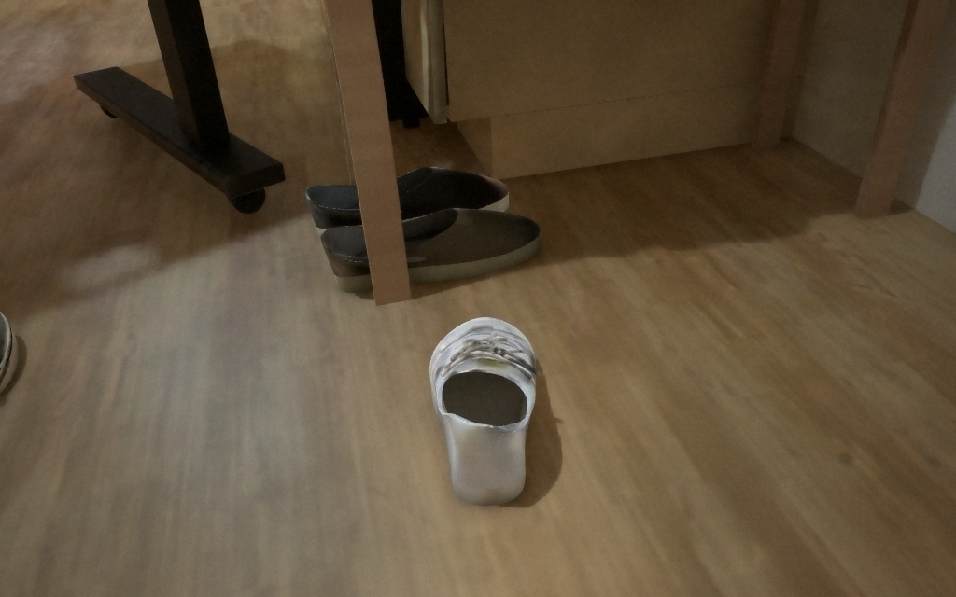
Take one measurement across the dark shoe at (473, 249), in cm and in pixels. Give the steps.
Physical span ≈ 8.2 cm
Edges: (468, 209), (477, 275)
Span in pixels = √((477 − 468)² + (275 − 209)²) = 67 px
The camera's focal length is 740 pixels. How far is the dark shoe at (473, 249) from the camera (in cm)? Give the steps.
Depth = focal length × physical span ÷ span in pixels = 740 × 8.2 ÷ 67 = 90.6 cm
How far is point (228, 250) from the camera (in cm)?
98.0
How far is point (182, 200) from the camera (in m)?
1.115
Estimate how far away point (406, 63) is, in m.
1.219
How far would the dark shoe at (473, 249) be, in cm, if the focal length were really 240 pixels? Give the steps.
Depth = focal length × physical span ÷ span in pixels = 240 × 8.2 ÷ 67 = 29.4 cm
